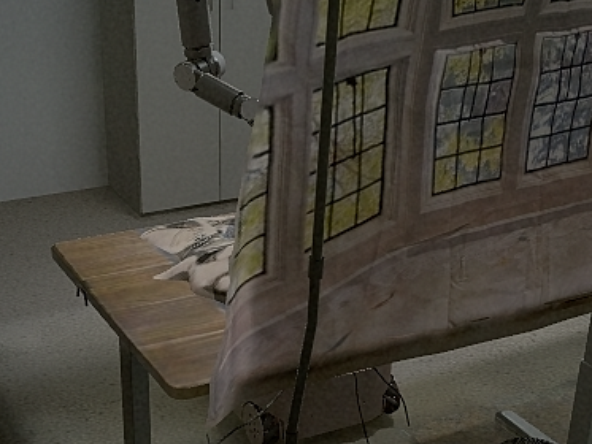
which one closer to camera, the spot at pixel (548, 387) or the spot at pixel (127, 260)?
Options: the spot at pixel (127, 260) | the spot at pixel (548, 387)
the spot at pixel (127, 260)

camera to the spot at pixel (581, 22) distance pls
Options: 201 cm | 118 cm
201 cm

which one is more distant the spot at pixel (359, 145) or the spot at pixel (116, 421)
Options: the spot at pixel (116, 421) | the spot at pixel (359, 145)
the spot at pixel (116, 421)

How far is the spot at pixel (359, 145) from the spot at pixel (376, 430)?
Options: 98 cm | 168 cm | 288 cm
168 cm

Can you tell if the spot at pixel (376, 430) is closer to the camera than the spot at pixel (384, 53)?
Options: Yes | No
No

